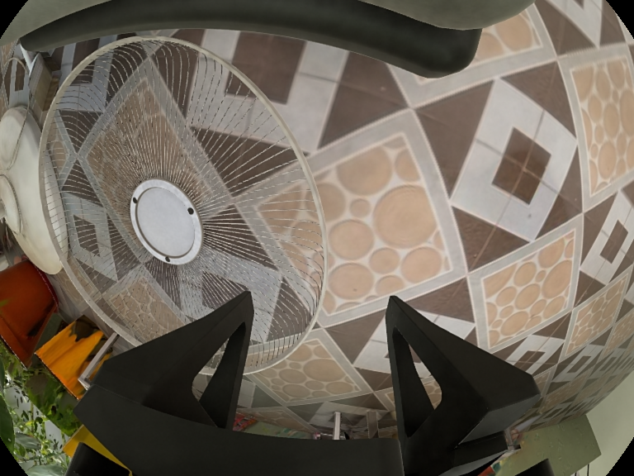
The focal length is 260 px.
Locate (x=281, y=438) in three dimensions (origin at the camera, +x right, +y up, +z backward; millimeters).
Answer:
(-6, -35, -35)

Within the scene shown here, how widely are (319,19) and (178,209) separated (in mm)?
263

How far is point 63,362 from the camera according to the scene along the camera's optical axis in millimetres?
333

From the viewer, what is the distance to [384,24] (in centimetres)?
10.0

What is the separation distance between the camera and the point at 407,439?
0.072 meters

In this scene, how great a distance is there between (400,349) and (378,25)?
0.524ft

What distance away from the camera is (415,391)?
0.085 metres

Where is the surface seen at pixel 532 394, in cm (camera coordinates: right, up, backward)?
(4.9, -3.5, -3.6)

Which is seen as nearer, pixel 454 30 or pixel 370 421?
pixel 454 30

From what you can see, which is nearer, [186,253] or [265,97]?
[265,97]

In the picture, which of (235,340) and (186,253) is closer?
(235,340)

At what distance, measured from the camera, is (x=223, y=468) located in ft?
0.099

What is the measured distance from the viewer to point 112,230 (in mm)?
311

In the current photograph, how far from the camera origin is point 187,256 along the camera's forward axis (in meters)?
0.313

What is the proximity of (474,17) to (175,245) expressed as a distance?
36.7 centimetres

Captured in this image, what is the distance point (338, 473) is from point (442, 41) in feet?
0.562

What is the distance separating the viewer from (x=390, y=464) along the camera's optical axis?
0.100 ft
